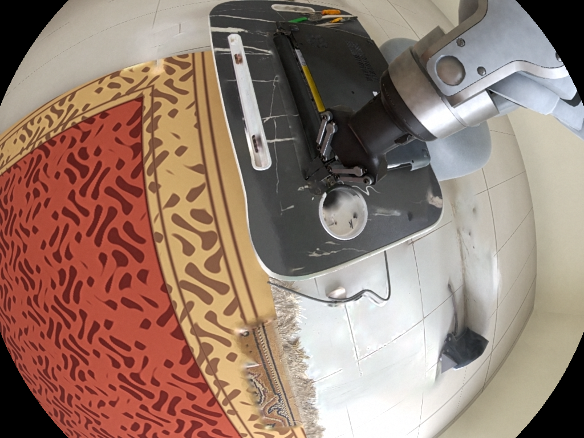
the dark grey angular fragment at (470, 343) observed depth = 69.0 cm
line length pixel (392, 95) to the dark grey angular fragment at (470, 343) = 122.7 cm
pixel (468, 159) / pixel (405, 127) distance = 59.2 cm
camera-to-pixel (405, 127) distance = 13.2 cm
camera-to-pixel (392, 95) distance = 12.2 cm
